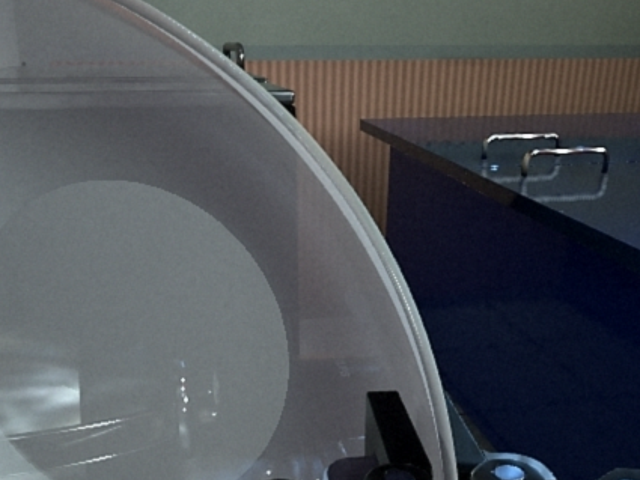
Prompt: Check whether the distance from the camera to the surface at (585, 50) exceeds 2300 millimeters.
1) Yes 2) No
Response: 2

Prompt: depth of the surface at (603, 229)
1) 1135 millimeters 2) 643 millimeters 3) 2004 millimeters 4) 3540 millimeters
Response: 2

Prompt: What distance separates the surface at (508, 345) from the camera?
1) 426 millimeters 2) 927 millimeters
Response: 2

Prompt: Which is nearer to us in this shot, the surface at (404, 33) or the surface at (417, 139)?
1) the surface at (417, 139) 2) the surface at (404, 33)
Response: 1

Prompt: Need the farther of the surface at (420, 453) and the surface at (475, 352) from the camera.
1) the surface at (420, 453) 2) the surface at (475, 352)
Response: 2

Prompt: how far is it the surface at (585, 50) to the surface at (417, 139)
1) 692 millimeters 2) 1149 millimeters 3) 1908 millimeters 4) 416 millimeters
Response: 1

